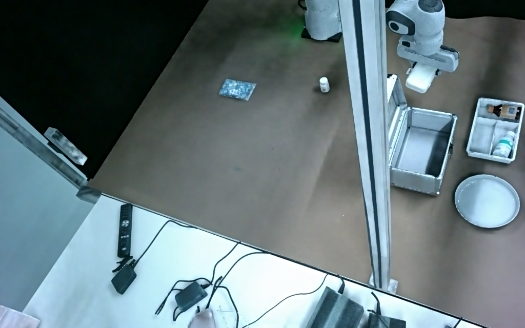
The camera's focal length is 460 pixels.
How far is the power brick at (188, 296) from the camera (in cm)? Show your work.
Actual span ≈ 11.8 cm
Edge pixels: (177, 305), (208, 283)
Span in the image = √((208 − 177)² + (305 − 283)²) = 38 px
Depth = focal length × actual span / span in the image = 460 × 11.8 / 38 = 142.8 cm
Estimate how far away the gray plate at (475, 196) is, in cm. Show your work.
Actual span ≈ 17.5 cm
Edge pixels: (487, 174), (487, 227)
Span in the image = 227 − 174 = 53 px
Depth = focal length × actual span / span in the image = 460 × 17.5 / 53 = 151.9 cm
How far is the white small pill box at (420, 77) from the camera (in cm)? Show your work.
Actual span ≈ 9.3 cm
Edge pixels: (406, 73), (431, 81)
Span in the image = √((431 − 406)² + (81 − 73)²) = 26 px
Depth = focal length × actual span / span in the image = 460 × 9.3 / 26 = 164.5 cm
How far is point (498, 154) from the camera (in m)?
1.48
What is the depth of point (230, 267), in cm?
154.3
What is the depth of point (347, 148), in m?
1.67
